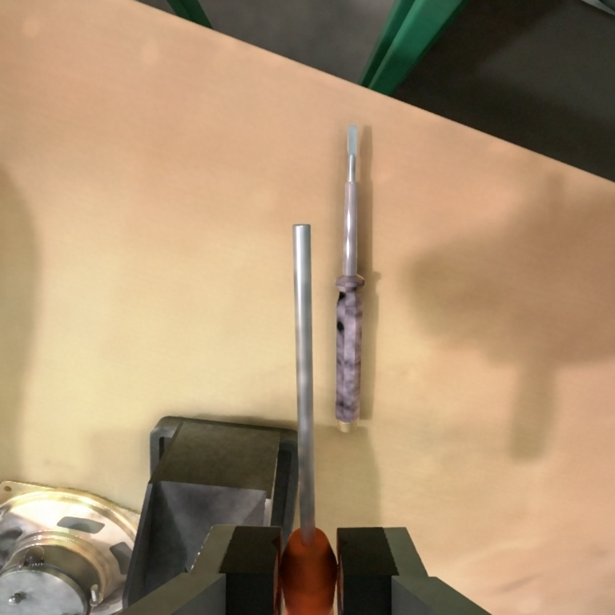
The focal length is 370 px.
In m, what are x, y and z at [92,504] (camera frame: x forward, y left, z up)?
(0.197, 0.116, -0.106)

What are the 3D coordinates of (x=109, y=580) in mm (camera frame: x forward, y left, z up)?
(202, 109, -150)

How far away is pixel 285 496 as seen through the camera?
0.18 metres

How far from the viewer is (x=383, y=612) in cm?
6.2

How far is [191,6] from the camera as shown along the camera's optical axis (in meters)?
0.35

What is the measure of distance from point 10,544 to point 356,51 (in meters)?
1.03

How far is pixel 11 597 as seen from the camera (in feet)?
0.59

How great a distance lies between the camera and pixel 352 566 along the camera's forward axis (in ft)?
0.21

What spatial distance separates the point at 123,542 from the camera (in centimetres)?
20.0

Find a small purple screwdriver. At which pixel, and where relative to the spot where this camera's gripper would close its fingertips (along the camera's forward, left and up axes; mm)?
(349,277), offset (71, -17, 67)

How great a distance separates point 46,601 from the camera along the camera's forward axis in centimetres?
18.5

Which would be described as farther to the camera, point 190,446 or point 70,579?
point 70,579

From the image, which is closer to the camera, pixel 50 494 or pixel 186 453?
pixel 186 453

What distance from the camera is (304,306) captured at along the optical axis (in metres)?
0.06

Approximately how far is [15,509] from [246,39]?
39.32 inches

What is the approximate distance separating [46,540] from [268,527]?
0.622 feet

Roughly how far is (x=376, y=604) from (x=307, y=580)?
0.01 m

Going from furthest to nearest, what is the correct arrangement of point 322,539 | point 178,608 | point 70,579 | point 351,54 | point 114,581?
point 351,54
point 114,581
point 70,579
point 322,539
point 178,608
